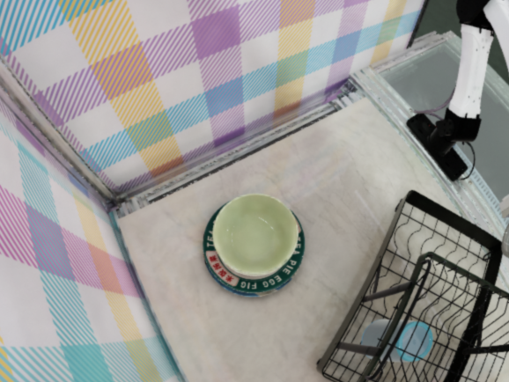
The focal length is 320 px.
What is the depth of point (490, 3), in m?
0.364
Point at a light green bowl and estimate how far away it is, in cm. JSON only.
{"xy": [251, 230], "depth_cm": 61.2}
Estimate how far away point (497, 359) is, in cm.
38.7
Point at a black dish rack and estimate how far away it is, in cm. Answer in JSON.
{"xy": [475, 231], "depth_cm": 50.5}
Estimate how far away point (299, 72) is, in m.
0.720
